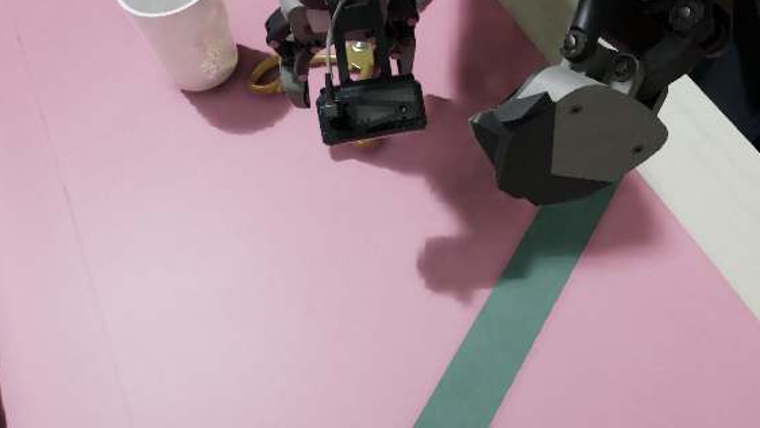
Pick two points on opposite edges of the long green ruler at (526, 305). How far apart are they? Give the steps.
Physical size ≈ 4.0 cm
Edges: (494, 286), (546, 317)
Apparent size = sqrt((546 - 494)^2 + (317 - 286)^2) = 61 px
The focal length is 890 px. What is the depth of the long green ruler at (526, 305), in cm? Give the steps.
Depth = focal length * physical size / apparent size = 890 * 4.0 / 61 = 58.4 cm
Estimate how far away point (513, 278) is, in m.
0.617
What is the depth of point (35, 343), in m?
0.650
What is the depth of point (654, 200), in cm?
63.9
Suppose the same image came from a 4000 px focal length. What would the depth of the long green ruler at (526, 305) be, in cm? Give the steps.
Depth = focal length * physical size / apparent size = 4000 * 4.0 / 61 = 262.3 cm
